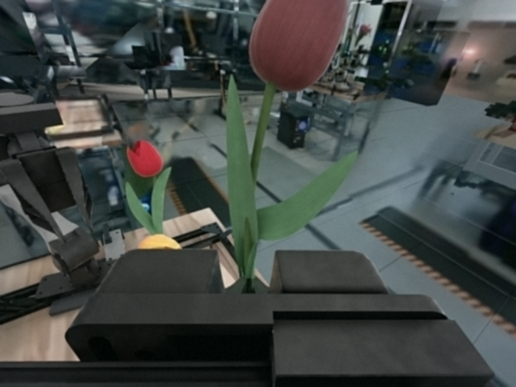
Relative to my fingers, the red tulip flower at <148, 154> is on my left.
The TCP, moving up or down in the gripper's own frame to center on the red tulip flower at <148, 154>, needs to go 0.7 inches up.
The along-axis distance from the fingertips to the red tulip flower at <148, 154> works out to 7.0 inches.
